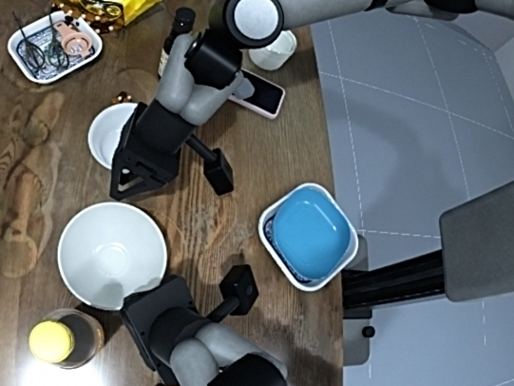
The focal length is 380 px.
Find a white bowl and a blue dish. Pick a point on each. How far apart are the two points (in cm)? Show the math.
White bowl: at (120, 248), depth: about 53.5 cm
Blue dish: at (304, 223), depth: about 61.2 cm
Offset in the image plane: about 28.5 cm
Depth offset = 61.2 - 53.5 = 7.7 cm
Distance = sqrt(offset in the image plane^2 + depth offset^2) = sqrt(28.5^2 + 7.7^2) = 29.5 cm
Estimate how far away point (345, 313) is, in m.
1.106
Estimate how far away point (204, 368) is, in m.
0.288
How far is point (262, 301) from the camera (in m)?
0.575
